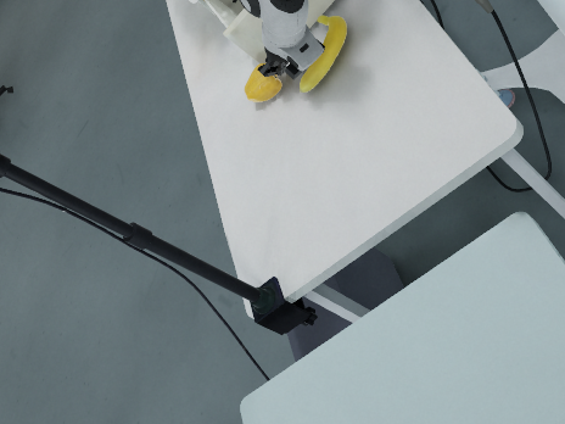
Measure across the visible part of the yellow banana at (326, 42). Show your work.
Real span: about 16.2 cm
Edges: (316, 85), (334, 15)
Apparent span = sqrt((334 - 316)^2 + (85 - 15)^2) = 72 px
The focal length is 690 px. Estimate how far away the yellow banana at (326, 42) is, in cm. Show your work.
Depth = focal length * real span / apparent span = 690 * 16.2 / 72 = 155.2 cm
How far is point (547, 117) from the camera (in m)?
1.932
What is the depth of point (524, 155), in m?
1.931
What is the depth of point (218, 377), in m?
2.404
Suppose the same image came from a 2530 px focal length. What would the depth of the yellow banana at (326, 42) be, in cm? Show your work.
Depth = focal length * real span / apparent span = 2530 * 16.2 / 72 = 569.2 cm
